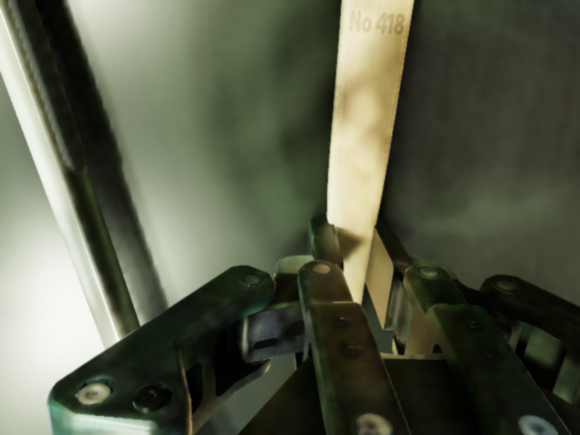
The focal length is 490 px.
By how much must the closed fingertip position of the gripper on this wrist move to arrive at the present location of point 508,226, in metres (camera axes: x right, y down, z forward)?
(0.059, -0.006, 0.002)

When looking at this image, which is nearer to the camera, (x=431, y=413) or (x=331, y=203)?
(x=431, y=413)

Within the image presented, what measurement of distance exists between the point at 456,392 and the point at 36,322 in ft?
0.505

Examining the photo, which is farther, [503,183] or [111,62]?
[503,183]

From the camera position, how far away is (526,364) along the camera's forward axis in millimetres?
128

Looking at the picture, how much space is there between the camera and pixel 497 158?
16.6cm

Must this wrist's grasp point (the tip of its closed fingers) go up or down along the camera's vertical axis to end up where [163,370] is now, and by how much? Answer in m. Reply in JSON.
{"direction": "down", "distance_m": 0.018}

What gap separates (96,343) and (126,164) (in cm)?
7.3

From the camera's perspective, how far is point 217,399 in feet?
0.371

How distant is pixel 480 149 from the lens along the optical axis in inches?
6.47

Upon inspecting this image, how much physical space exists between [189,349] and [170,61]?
9.1cm

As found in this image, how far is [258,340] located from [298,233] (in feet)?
0.191

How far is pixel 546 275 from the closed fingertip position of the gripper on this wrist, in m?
0.079

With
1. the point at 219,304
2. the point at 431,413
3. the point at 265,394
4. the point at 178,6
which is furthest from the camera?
the point at 265,394

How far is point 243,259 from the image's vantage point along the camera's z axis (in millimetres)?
175

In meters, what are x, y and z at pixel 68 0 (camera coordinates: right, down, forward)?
(-0.064, -0.063, 0.141)

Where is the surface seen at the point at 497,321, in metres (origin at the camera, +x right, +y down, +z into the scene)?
(0.052, 0.026, 0.122)

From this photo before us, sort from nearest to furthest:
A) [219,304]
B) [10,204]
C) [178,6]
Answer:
[219,304] → [178,6] → [10,204]

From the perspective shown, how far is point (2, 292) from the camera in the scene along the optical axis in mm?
176

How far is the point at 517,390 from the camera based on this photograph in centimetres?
8.3

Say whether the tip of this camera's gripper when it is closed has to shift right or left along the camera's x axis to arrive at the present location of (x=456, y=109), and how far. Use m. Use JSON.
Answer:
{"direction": "right", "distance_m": 0.034}

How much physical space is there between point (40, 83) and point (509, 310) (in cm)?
13.5

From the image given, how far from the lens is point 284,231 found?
172mm

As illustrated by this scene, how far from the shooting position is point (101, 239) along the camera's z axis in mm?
154

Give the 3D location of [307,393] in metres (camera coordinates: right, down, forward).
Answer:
(0.003, 0.032, 0.089)

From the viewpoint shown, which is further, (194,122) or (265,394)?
(265,394)

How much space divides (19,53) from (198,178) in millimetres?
61
